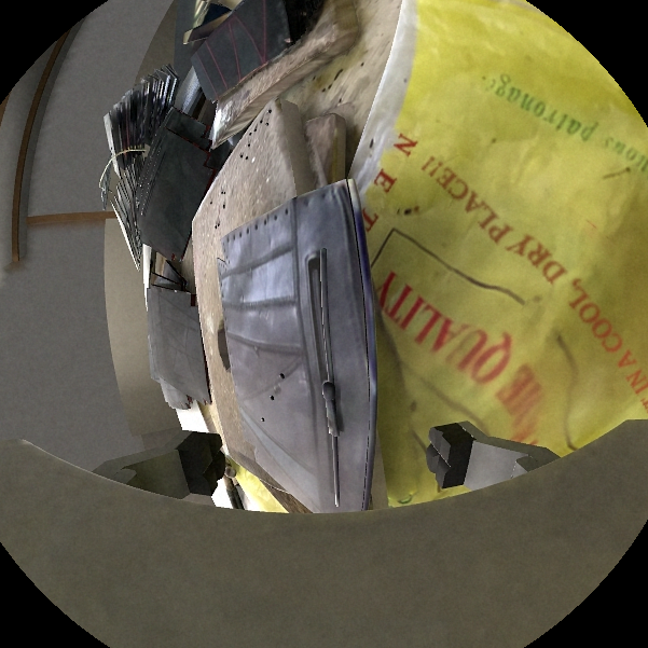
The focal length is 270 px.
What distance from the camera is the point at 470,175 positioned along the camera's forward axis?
110 mm

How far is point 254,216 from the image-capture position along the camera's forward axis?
202mm

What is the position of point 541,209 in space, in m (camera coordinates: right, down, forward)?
(0.107, -0.055, 0.090)

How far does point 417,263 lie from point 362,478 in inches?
4.59

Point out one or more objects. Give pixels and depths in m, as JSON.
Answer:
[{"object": "flat rectangular slab", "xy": [324, 152], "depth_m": 0.166}]

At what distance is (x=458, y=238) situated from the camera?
121mm

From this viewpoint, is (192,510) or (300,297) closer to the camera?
(192,510)

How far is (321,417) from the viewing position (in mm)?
125

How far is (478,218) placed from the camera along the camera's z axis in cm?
11.2

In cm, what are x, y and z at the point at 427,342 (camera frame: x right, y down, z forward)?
(5.9, 1.0, 14.3)

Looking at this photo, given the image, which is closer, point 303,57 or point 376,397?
point 376,397

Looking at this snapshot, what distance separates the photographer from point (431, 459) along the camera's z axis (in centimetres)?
8.1

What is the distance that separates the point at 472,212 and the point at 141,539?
16.4 centimetres

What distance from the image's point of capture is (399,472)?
6.38 inches

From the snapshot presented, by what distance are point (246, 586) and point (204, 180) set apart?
41.5cm

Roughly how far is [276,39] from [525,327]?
324mm

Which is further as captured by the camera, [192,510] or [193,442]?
[193,442]

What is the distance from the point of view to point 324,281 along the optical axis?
0.344ft
